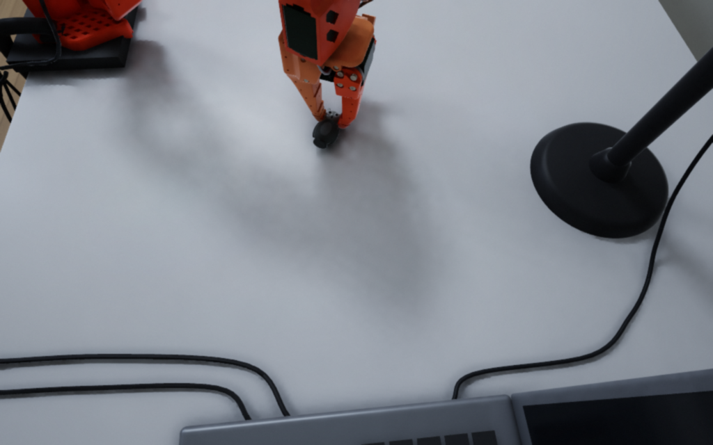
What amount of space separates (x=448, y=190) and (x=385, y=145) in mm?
72

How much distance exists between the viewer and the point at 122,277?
1.024 ft

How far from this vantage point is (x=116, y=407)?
272 millimetres

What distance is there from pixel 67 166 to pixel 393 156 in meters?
0.290

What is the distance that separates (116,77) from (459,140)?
34.5 cm

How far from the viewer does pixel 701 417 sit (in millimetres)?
163

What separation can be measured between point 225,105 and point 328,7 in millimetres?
186

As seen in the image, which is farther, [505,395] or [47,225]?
[47,225]

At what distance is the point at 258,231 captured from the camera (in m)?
0.333

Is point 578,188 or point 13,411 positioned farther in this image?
point 578,188

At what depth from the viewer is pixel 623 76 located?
421 mm

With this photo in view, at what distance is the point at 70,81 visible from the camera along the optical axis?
398 millimetres

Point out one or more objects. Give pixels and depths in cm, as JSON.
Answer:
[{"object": "cords", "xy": [231, 393], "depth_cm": 27.4}, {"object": "grey figurine", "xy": [322, 137], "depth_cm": 36.0}]

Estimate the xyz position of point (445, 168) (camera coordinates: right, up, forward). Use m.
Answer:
(0.081, 0.049, 0.365)

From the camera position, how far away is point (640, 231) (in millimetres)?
337

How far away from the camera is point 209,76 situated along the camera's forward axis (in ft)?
1.331

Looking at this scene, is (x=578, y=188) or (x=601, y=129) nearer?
(x=578, y=188)

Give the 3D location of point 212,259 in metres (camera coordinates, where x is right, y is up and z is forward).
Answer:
(-0.115, -0.029, 0.321)
